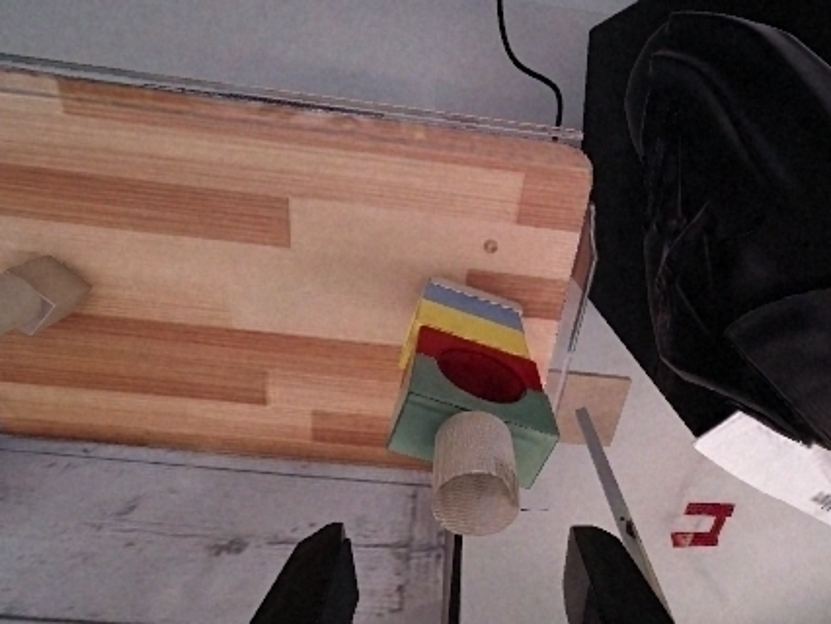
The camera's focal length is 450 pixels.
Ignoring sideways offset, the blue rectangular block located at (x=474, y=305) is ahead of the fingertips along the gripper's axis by 16.3 centimeters.
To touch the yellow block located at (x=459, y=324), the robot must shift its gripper 0.2 centimeters left, 0.1 centimeters up and 12.8 centimeters forward.
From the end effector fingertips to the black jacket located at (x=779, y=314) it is 29.3 centimeters.
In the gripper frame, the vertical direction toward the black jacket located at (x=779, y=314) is down.
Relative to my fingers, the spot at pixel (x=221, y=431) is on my left.
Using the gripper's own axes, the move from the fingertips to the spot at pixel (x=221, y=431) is 17.7 centimeters left, 11.5 centimeters down and 19.0 centimeters forward.
